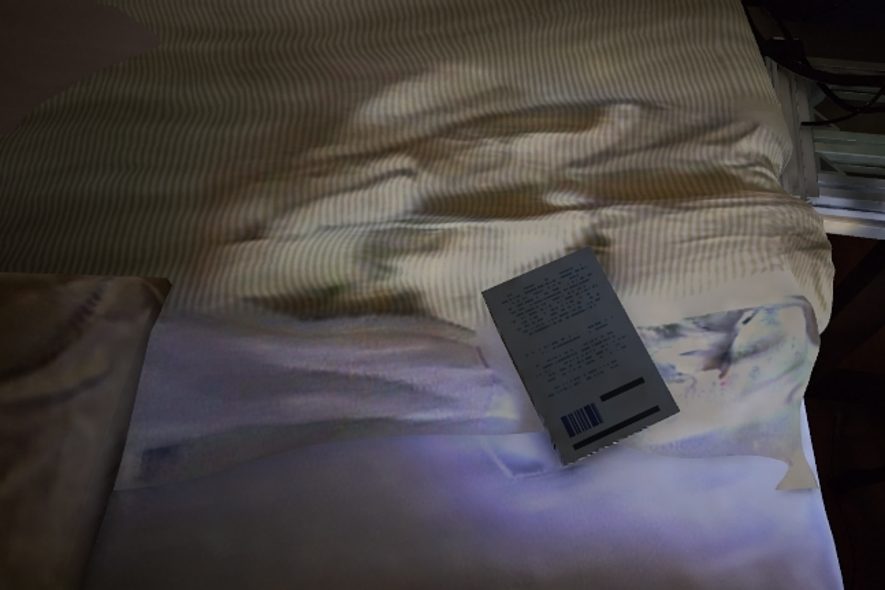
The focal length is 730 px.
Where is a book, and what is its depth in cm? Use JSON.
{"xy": [599, 390], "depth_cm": 72.7}
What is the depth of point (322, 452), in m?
0.73
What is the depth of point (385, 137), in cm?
84.4
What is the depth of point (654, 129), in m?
0.85
